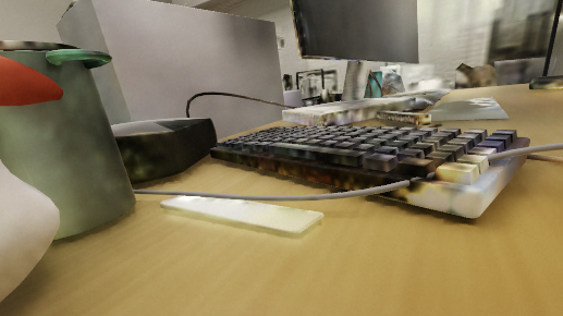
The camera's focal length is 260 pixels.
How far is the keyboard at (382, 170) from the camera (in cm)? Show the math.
Real size ~ 23.1 cm
Edge pixels: (247, 166), (515, 174)
Size in the image = sqrt((515 - 247)**2 + (174 - 166)**2) = 268 px
Distance from the camera = focal length * real size / size in the image = 260 * 23.1 / 268 = 22.4 cm
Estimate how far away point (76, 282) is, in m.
0.145
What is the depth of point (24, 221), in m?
0.110
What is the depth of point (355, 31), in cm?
43.9
